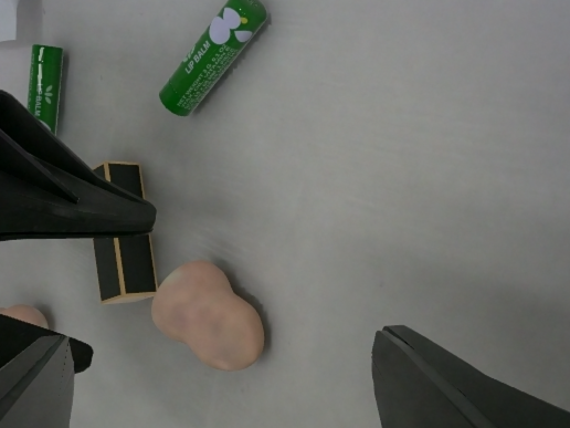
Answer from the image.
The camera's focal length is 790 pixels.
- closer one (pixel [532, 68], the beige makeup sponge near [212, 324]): pixel [532, 68]
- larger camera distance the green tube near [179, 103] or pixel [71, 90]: pixel [71, 90]
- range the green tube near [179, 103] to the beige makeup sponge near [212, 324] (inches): 4
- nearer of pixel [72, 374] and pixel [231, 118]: pixel [72, 374]
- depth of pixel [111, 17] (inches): 18
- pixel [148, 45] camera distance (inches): 17
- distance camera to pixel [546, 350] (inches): 11
